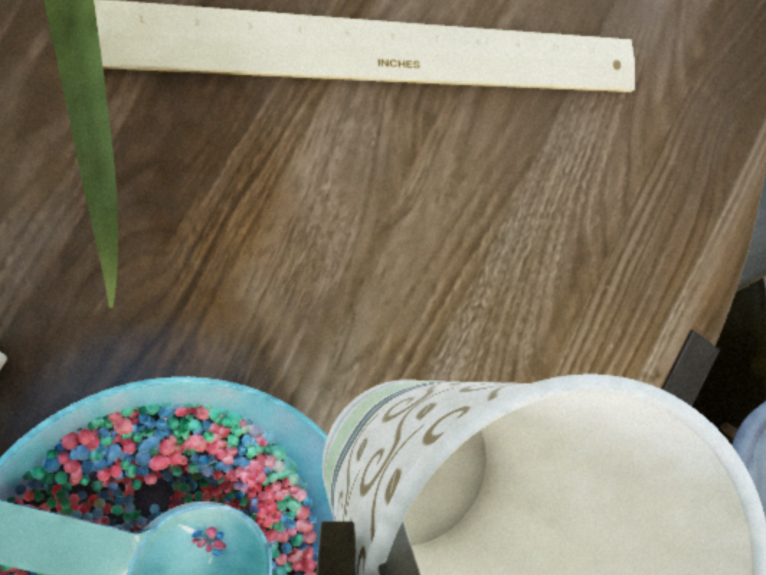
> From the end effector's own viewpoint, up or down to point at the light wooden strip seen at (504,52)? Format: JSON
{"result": "up"}
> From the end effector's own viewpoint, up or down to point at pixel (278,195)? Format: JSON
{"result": "up"}
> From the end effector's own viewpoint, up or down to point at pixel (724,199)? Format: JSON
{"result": "up"}
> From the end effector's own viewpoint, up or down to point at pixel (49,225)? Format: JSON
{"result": "up"}
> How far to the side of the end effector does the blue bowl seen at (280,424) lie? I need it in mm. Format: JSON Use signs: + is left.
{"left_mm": 32}
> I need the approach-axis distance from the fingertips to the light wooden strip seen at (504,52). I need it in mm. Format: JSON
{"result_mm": 242}
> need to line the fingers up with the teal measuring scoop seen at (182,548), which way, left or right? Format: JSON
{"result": "left"}
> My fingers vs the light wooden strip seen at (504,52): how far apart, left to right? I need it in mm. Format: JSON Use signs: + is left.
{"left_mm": -86}
